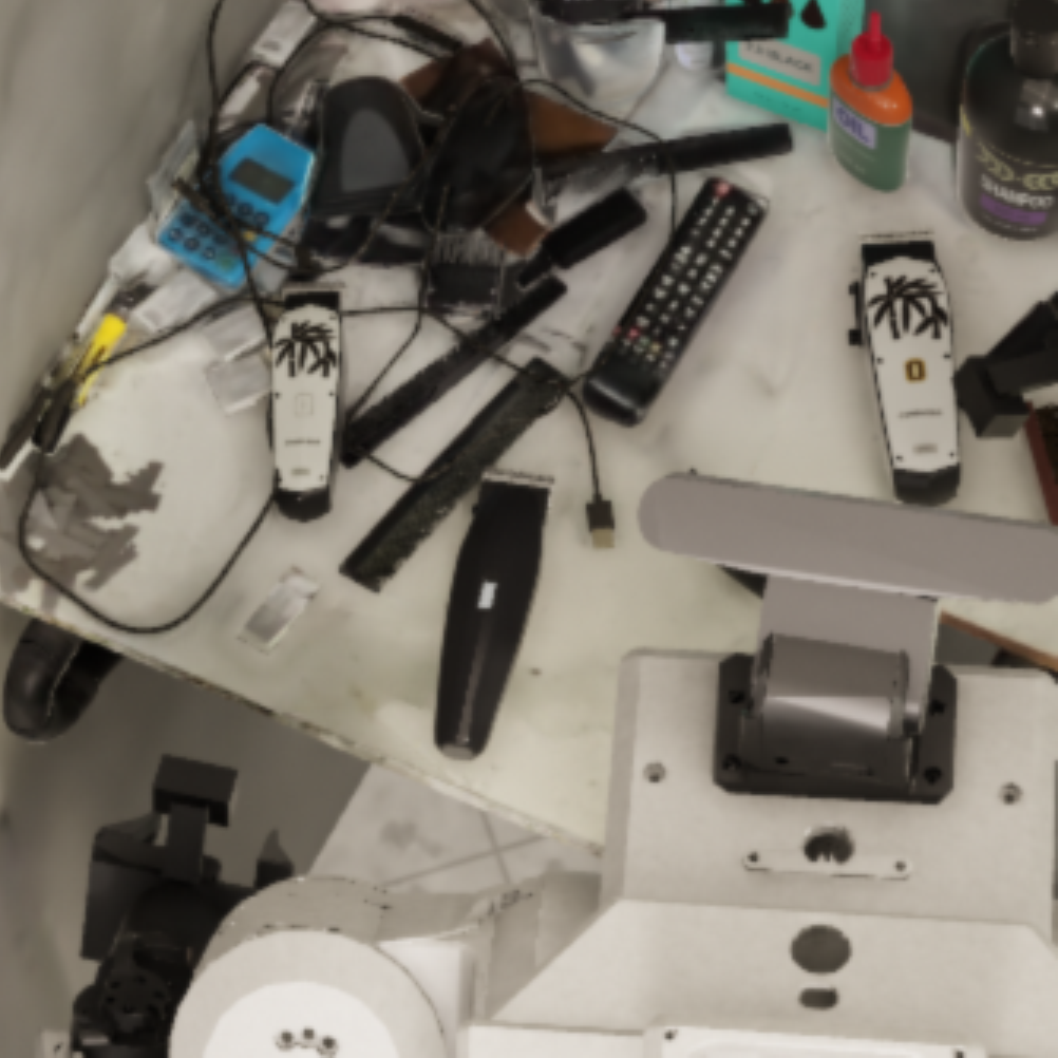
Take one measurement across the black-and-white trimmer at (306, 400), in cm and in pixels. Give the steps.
True size ≈ 4.4 cm
Edges: (272, 400), (345, 400)
Apparent size = 345 − 272 = 73 px
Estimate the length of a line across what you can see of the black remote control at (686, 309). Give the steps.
True size ≈ 3.9 cm
Edges: (651, 288), (706, 322)
Apparent size = √((706 − 651)² + (322 − 288)²) = 65 px
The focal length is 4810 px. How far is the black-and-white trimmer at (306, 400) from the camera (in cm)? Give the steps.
Distance = focal length × true size ÷ apparent size = 4810 × 4.4 ÷ 73 = 289.9 cm
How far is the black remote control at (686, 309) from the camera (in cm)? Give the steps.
Distance = focal length × true size ÷ apparent size = 4810 × 3.9 ÷ 65 = 288.6 cm
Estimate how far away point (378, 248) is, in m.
2.966
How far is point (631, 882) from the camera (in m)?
1.985
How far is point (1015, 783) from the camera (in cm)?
199.3
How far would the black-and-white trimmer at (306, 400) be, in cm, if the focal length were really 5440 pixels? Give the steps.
Distance = focal length × true size ÷ apparent size = 5440 × 4.4 ÷ 73 = 327.9 cm
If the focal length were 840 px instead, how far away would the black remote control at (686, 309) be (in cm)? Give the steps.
Distance = focal length × true size ÷ apparent size = 840 × 3.9 ÷ 65 = 50.4 cm
